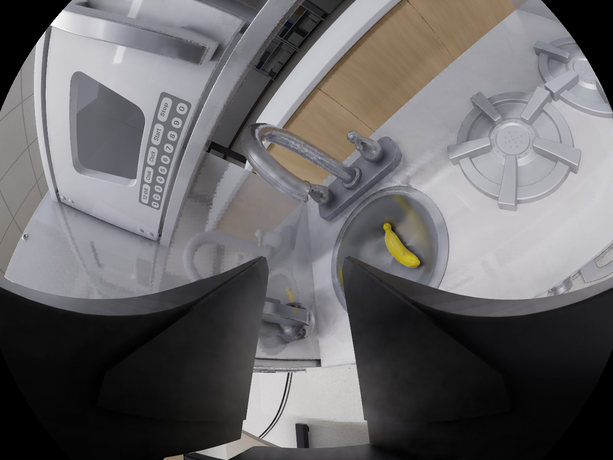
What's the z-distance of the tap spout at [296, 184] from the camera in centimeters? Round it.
Approximately 18 centimetres
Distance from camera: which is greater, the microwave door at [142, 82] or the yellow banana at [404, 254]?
The yellow banana
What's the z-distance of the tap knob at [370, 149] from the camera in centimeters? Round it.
Approximately 25 centimetres
